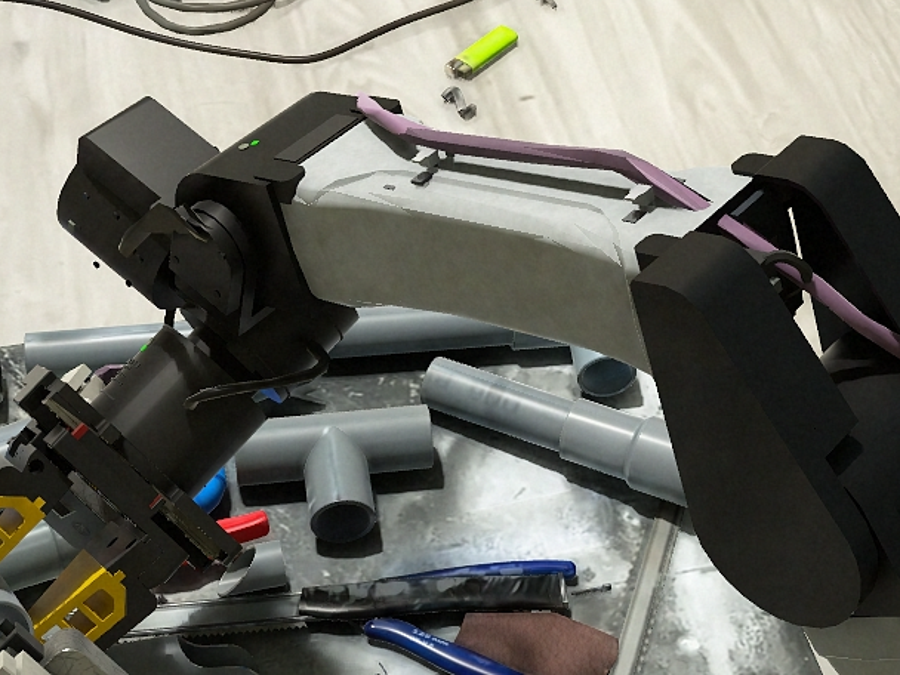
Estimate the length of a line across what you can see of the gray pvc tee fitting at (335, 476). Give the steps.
Physical size ≈ 6.7 cm
Opposite edges: (330, 413), (342, 541)
Size in the image = √((342 - 330)² + (541 - 413)²) = 129 px
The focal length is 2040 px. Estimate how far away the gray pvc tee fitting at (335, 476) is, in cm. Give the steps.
Depth = focal length · physical size / size in the image = 2040 · 6.7 / 129 = 106.0 cm
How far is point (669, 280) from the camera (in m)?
0.60
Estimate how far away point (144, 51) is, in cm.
177.1
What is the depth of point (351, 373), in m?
1.12
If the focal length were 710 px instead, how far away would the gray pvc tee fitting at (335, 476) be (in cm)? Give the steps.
Depth = focal length · physical size / size in the image = 710 · 6.7 / 129 = 36.9 cm
